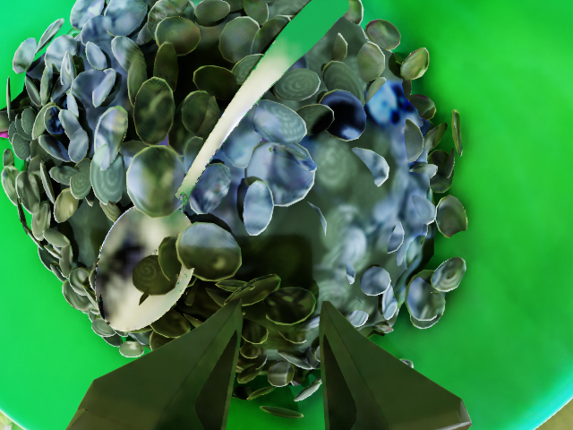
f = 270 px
3D dist the metal spoon near (142, 230) to the dark disc near (277, 304) ... 6.7 cm
width of the dark disc near (277, 304) ... 2.2 cm
the dark disc near (277, 304) distance to camera ... 11.7 cm
